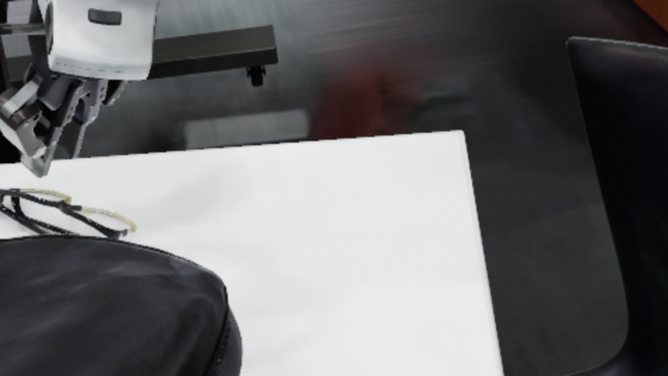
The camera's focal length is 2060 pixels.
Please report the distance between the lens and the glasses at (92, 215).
The depth is 1.49 m.
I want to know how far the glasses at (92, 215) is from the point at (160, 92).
Straight line: 1.60 m.
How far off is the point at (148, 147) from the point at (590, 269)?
Approximately 0.69 m.
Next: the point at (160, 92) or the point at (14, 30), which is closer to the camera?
Closer: the point at (14, 30)
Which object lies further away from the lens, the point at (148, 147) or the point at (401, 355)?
Probably the point at (148, 147).
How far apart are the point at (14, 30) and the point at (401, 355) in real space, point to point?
About 0.33 m.
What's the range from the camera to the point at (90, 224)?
The camera is 1.48 m from the point at (90, 224).
